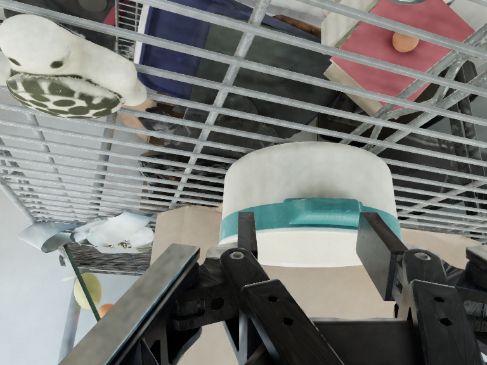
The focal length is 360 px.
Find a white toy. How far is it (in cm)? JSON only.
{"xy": [34, 51], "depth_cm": 11.8}
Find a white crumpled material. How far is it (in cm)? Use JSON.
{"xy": [131, 232], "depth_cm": 39.1}
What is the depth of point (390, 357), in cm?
8.2
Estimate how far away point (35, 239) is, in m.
0.414
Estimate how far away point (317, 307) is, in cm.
39.4
